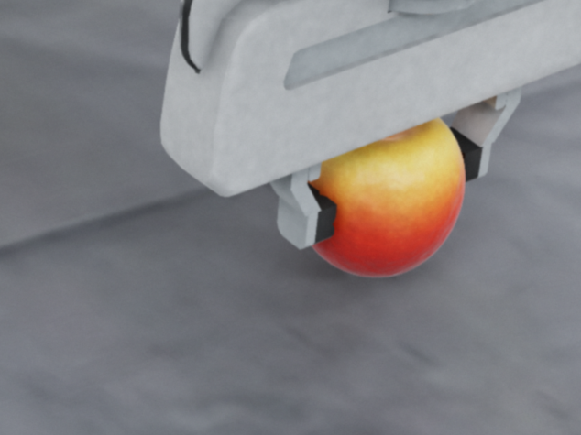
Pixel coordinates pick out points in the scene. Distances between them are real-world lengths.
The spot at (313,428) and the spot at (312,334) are 2 in apart.
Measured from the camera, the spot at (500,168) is 36 in away.
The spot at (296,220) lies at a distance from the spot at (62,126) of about 7 in.
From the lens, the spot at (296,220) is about 31 in away.
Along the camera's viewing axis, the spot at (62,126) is 36 in out.
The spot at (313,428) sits 30 in from the camera.
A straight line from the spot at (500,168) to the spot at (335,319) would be 5 in long.
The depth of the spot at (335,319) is 32 in.
